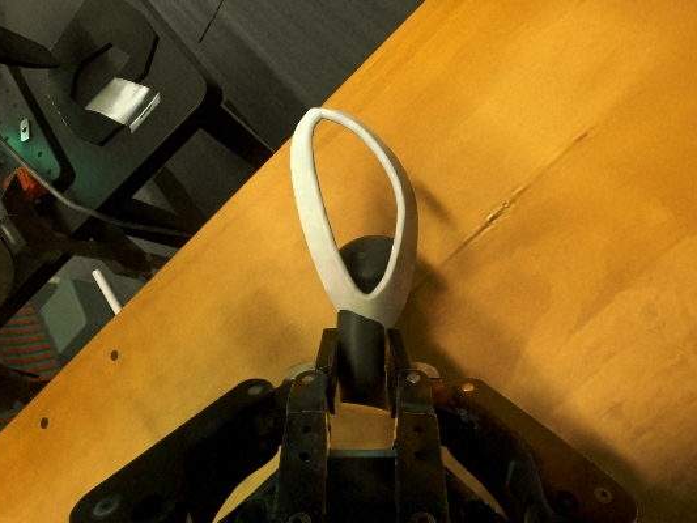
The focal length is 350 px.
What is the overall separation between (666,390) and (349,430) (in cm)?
16.5

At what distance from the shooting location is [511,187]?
204 millimetres

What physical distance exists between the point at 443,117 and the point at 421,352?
0.149 meters

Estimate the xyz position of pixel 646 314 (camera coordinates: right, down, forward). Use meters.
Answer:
(0.152, 0.027, 0.173)

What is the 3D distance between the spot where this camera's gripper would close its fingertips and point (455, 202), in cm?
10.6

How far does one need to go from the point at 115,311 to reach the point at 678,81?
1.609m

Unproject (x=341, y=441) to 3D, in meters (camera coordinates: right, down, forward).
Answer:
(-0.003, 0.107, 0.210)

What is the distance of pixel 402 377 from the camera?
12.9 centimetres

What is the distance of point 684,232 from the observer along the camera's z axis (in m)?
0.173

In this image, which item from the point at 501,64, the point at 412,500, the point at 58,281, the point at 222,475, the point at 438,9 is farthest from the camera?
the point at 58,281

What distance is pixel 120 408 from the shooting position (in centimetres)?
26.4

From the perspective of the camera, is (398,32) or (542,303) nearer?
(542,303)

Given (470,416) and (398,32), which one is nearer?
(470,416)

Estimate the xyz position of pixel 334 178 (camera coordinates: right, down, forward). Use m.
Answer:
(-0.009, -0.057, 0.241)

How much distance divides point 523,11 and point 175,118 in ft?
0.928

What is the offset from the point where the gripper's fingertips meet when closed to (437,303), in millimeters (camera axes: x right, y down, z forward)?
(46, -18, 31)

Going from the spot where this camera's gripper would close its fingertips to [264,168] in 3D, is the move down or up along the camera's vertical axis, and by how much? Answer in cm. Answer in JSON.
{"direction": "up", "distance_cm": 11.1}

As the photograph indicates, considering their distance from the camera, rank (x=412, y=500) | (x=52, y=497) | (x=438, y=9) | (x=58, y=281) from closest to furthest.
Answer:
(x=412, y=500), (x=438, y=9), (x=52, y=497), (x=58, y=281)

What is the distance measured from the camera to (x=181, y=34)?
1.565 m

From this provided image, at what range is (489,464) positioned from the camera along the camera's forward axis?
4.27 inches

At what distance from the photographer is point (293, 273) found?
0.783 ft

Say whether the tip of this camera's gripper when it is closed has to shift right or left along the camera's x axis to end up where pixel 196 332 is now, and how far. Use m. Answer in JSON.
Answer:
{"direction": "left", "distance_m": 0.114}

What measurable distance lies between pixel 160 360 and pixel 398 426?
0.221 m

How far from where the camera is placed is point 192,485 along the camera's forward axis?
9.9 cm

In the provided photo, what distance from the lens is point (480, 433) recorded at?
0.111 meters

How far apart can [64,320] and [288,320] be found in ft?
4.764

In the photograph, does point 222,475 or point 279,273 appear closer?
point 222,475
